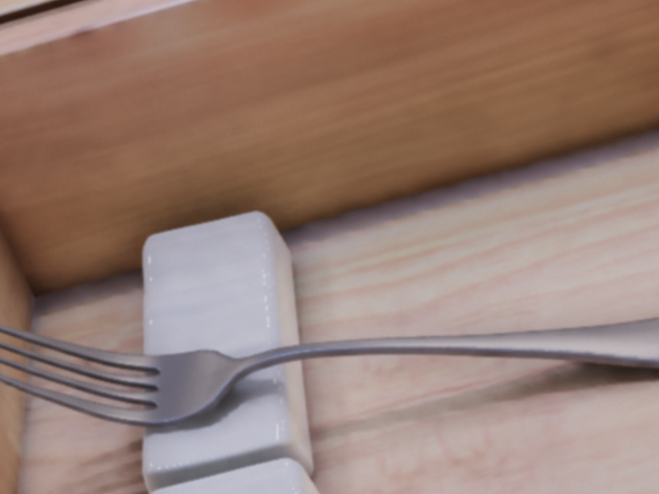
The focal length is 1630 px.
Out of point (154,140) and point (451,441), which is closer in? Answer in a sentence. The nearer to the camera, of point (154,140) and point (451,441), is point (451,441).
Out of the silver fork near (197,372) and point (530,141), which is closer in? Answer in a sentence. The nearer to the camera, of the silver fork near (197,372) and point (530,141), is the silver fork near (197,372).
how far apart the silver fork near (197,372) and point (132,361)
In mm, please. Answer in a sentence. Measured in 3D, the distance from the silver fork near (197,372) to point (132,361) is 19 mm.
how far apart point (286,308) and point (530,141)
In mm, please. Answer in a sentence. The direct distance between point (286,308) and point (530,141) works out to 99 mm.
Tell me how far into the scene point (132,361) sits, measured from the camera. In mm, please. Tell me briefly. Point (132,361) lies at roughly 449 mm from the camera.
